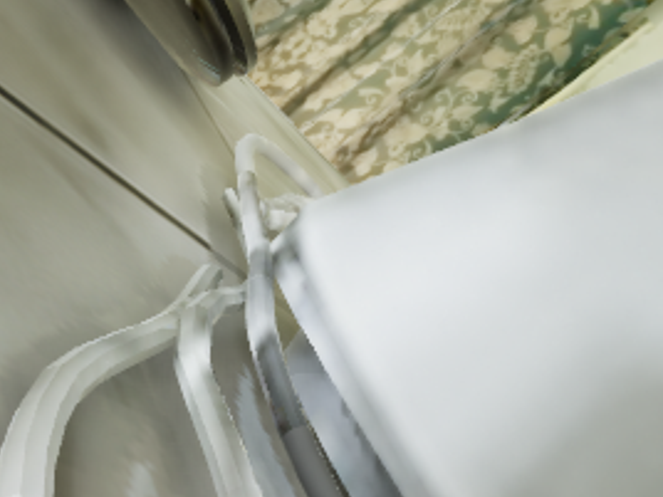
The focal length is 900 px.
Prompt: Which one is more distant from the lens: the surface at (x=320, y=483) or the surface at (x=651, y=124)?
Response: the surface at (x=651, y=124)

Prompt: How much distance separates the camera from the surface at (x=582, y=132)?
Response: about 16.7 cm

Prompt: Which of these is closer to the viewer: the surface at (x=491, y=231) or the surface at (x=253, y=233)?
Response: the surface at (x=491, y=231)

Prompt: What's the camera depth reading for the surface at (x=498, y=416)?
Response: about 13.8 cm

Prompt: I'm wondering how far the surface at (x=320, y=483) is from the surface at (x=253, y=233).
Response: about 6.9 cm

